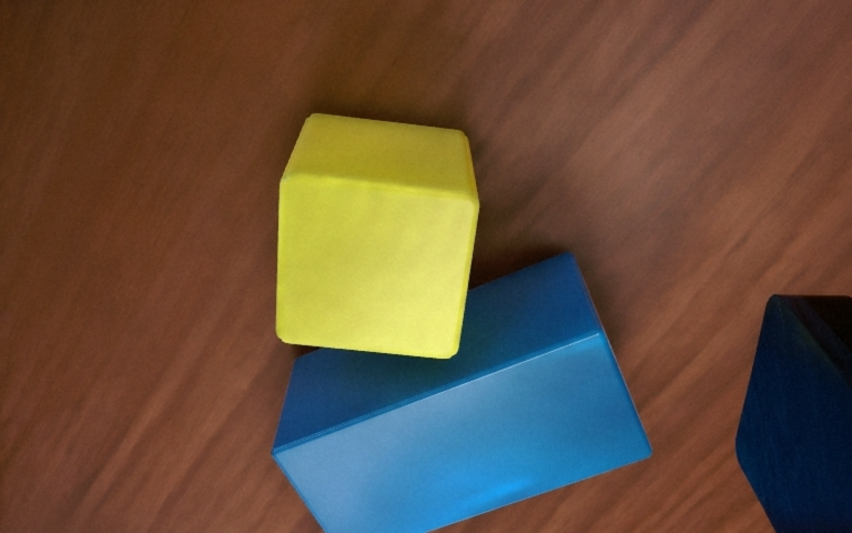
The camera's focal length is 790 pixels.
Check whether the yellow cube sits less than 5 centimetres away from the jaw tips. Yep.
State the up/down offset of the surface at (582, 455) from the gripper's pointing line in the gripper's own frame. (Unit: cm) Moving 4.2 centimetres down aligns it.
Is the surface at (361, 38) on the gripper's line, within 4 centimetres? Yep.
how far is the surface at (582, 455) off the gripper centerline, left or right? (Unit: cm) Roughly 3.5 centimetres right.
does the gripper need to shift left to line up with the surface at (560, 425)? Nope.
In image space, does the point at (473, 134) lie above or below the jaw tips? In the picture, the point at (473, 134) is above the jaw tips.
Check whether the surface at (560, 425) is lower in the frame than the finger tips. Yep.
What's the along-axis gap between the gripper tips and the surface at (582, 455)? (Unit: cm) 2.2 centimetres forward.
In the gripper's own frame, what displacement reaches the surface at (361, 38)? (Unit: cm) Move 0.3 centimetres left, 2.2 centimetres up and 5.1 centimetres forward.
